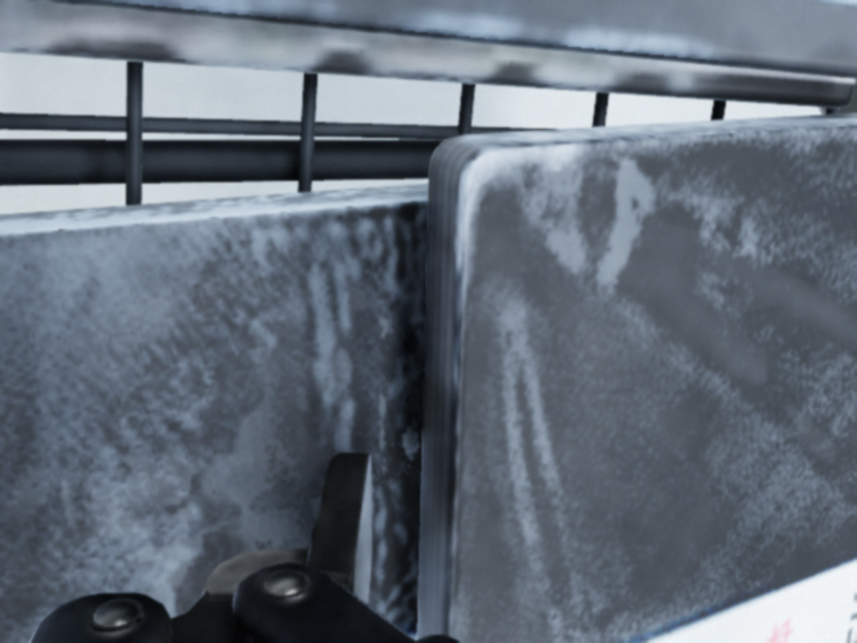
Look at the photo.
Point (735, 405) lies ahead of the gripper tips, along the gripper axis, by 0.2 in.
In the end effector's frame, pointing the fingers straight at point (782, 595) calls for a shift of 1.5 in to the right and 1.4 in down.
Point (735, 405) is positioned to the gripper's right.
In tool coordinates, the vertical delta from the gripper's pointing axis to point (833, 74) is 2.6 in up.
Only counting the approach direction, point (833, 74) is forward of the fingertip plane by 0.6 in.
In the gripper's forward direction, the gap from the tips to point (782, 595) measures 0.7 in.
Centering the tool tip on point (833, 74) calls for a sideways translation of 1.4 in to the right.
